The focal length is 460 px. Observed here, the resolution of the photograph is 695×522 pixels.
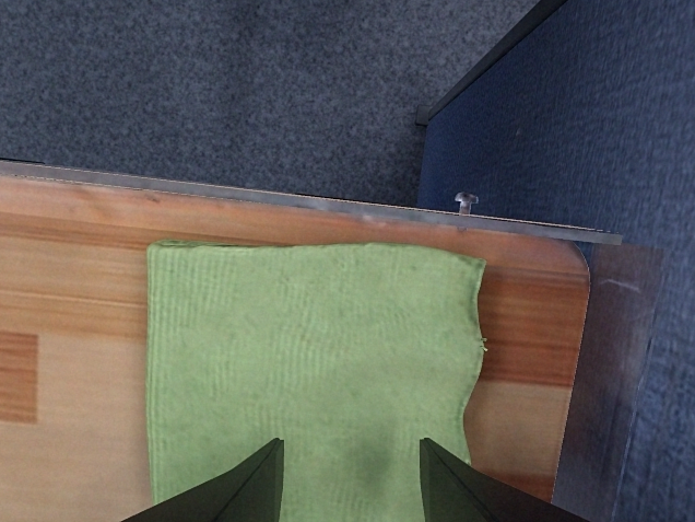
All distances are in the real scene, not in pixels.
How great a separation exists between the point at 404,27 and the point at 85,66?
493mm

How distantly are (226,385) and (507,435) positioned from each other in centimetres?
9.3

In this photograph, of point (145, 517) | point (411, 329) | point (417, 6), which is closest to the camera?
point (145, 517)

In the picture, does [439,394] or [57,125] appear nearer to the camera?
[439,394]

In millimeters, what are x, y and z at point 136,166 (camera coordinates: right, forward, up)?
(-335, 726, 149)

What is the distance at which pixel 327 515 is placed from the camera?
14.4 centimetres

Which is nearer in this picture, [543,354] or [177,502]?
[177,502]

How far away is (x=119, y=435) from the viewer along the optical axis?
151mm

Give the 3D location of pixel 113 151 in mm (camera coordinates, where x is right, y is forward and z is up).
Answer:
(-370, 722, 172)

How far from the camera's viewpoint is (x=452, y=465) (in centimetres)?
9.4

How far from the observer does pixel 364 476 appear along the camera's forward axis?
0.143 metres

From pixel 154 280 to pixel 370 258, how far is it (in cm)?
6.3

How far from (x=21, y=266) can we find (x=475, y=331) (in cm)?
14.1

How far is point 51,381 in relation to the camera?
0.148 meters

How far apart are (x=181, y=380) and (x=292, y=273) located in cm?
4.6

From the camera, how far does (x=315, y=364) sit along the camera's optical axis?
136 mm

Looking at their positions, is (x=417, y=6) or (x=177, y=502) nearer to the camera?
(x=177, y=502)

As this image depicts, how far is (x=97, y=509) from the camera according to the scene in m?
0.155

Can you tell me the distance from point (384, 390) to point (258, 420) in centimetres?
3.9

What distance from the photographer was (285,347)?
136 millimetres

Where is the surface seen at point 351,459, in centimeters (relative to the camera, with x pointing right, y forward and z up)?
(0.1, 14.2, -6.1)

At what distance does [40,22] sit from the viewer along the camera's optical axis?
2.278 feet

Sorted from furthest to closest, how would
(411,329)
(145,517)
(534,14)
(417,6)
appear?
1. (417,6)
2. (534,14)
3. (411,329)
4. (145,517)
